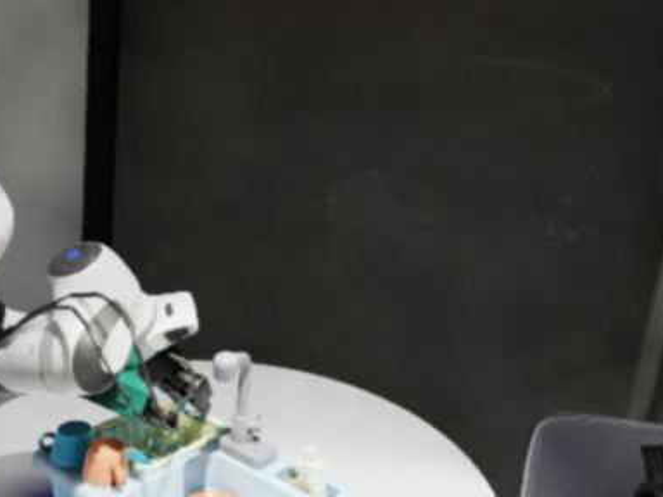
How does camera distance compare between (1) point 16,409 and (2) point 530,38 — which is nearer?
(1) point 16,409

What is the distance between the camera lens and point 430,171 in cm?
168.1

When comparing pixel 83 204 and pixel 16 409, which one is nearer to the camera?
pixel 16 409

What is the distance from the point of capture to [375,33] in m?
1.67

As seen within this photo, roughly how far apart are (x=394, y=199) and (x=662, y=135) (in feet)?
1.98

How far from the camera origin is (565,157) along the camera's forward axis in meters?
1.57

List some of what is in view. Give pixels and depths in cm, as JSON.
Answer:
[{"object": "yellow green dish rack", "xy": [194, 434], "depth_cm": 108.3}, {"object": "blue toy cup", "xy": [76, 446], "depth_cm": 92.2}, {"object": "orange toy cup", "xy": [104, 458], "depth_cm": 88.6}]

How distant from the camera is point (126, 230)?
2.03m

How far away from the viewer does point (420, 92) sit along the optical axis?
165.4cm

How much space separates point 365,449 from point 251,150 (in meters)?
0.89

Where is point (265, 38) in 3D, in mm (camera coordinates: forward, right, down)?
(1765, -170, -536)

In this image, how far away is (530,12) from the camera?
1538 millimetres

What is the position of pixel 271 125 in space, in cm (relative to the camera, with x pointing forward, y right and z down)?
(180.3, -15.6, -32.2)

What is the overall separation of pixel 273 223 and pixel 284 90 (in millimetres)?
349

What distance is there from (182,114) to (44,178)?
0.42 metres

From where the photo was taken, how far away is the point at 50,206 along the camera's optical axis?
170.1cm

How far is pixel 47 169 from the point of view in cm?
166.6

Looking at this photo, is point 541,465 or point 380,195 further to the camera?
point 380,195
